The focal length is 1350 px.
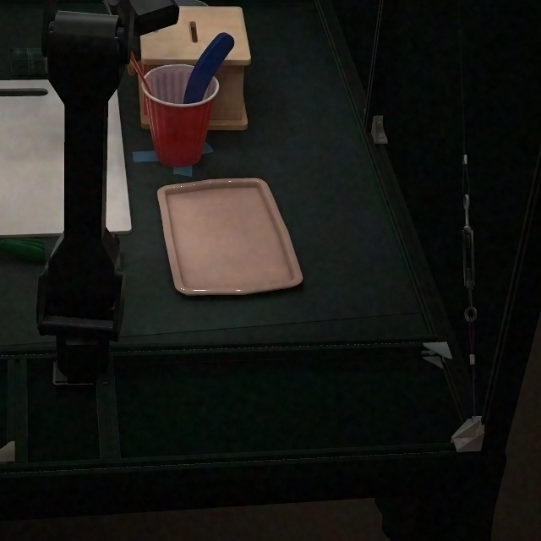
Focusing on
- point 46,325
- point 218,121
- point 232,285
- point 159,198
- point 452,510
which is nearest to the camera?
point 46,325

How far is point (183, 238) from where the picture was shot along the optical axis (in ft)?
5.499

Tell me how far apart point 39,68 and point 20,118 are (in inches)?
4.88

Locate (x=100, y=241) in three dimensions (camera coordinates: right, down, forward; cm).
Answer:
(-17.5, -3.0, 138.5)

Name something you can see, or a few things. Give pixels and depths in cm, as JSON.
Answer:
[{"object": "pink tray", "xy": [218, 225], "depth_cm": 170.3}, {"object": "blue utensil", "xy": [213, 52], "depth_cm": 175.7}]

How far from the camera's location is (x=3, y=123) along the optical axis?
1.847 metres

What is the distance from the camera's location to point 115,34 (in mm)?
1281

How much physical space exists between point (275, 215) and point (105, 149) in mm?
402

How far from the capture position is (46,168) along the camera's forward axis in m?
1.772

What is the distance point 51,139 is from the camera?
71.84 inches

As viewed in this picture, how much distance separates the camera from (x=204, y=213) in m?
1.720

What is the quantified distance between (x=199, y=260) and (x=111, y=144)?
27.4cm

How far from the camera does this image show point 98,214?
4.499 ft

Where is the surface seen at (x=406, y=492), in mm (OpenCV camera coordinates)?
(150, 246, 1493)

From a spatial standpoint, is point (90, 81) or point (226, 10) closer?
point (90, 81)

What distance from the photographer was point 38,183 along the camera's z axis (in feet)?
5.727

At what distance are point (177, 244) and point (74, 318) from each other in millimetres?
276

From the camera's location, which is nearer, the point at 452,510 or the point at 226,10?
the point at 452,510
